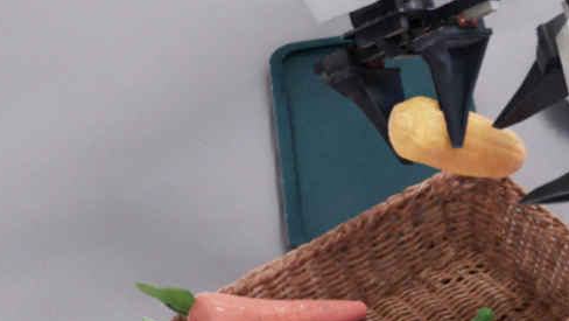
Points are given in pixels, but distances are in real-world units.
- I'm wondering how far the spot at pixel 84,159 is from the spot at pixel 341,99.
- 0.7 feet
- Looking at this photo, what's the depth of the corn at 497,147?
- 5.4 feet
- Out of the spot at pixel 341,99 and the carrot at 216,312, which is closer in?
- the carrot at 216,312
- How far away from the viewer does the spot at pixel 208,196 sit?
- 6.0 feet
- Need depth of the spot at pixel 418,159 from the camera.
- 5.3 feet
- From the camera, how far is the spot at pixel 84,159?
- 6.2 feet
